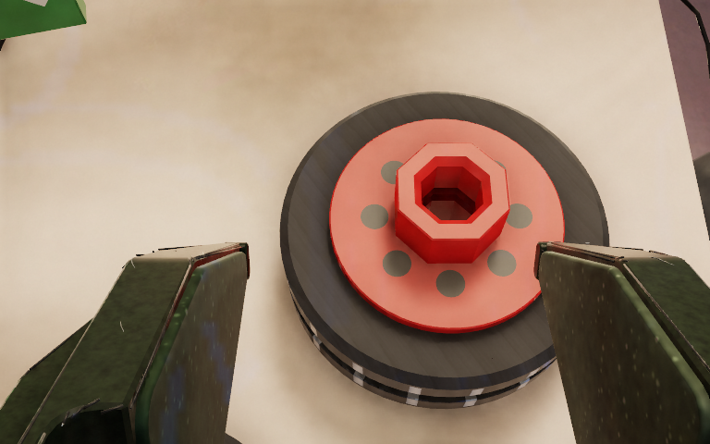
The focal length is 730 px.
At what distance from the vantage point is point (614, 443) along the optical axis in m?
0.079

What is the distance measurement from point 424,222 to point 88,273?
8.8 cm

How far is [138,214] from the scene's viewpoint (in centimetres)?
18.5

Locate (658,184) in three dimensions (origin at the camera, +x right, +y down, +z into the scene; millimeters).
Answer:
(78, -10, 187)

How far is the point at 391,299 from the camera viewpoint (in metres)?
0.147

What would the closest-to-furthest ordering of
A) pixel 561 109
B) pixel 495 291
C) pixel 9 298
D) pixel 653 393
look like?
pixel 653 393 → pixel 495 291 → pixel 9 298 → pixel 561 109

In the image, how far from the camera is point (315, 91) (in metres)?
0.201

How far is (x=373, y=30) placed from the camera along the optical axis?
8.28 inches

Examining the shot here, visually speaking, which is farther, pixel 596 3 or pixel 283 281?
pixel 596 3

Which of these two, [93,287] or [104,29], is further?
[104,29]

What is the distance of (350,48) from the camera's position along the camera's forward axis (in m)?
0.208

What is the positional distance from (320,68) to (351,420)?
0.319ft

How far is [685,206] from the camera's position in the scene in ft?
0.604

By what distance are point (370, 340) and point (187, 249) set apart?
0.061 meters

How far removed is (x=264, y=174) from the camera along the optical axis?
19.0cm

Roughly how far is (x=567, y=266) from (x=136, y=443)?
0.194 ft

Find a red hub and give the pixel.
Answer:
[464,224]

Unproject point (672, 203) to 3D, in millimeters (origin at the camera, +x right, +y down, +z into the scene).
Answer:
(81, -5, 185)
